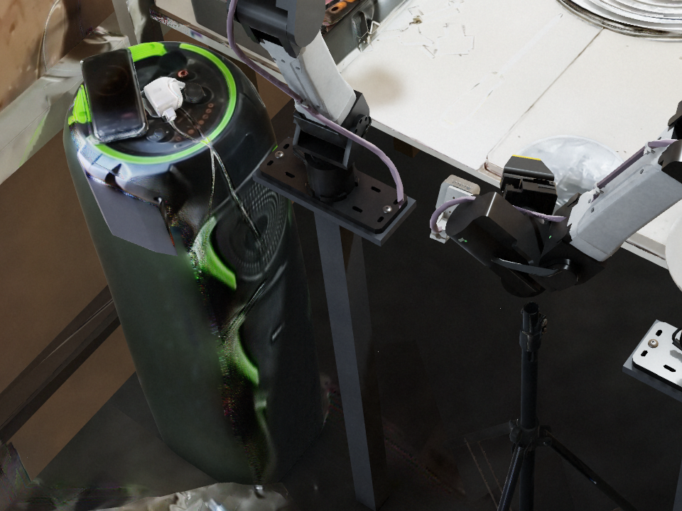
Checking the white charger near x=170, y=100 against the surface at x=670, y=336, the one with less depth is the surface at x=670, y=336.
Checking the surface at x=106, y=274 against the surface at x=311, y=97, the one with less depth is the surface at x=311, y=97.
Checking the surface at x=390, y=167 against the surface at x=361, y=299, the one with less depth is the surface at x=390, y=167.
The distance from the camera to the phone near x=111, y=121 is 2.10 m.
